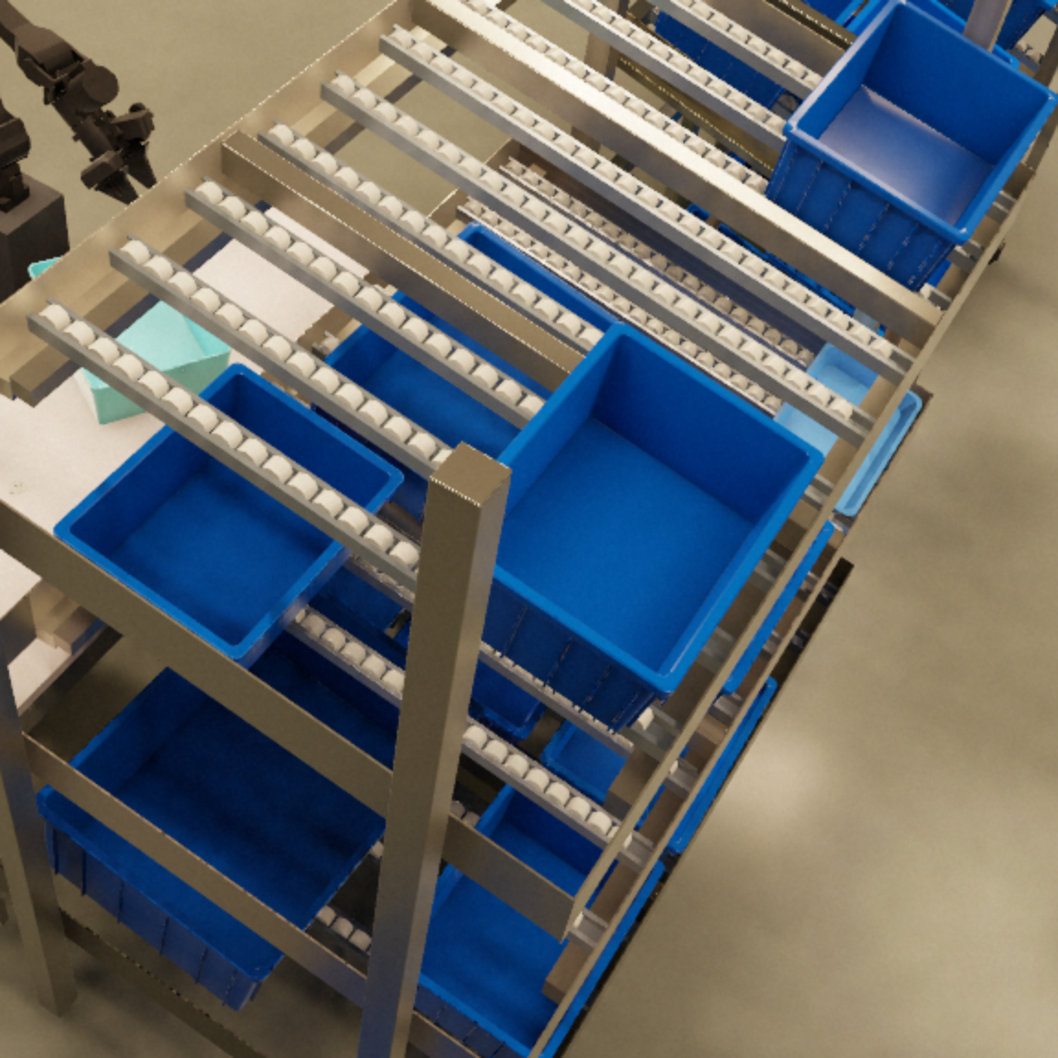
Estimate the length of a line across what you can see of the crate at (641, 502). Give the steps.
Actual size: about 40.6 cm
Edges: (523, 670), (713, 380)
Size in pixels = sqrt((713 - 523)^2 + (670 - 380)^2) = 347 px
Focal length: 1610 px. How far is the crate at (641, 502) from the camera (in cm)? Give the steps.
Distance from the camera = focal length * actual size / size in pixels = 1610 * 40.6 / 347 = 188.4 cm
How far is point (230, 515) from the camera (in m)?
2.326
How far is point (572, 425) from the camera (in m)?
1.901
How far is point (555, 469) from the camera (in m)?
1.908
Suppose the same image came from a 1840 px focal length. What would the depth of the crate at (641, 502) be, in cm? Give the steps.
Distance from the camera = focal length * actual size / size in pixels = 1840 * 40.6 / 347 = 215.3 cm
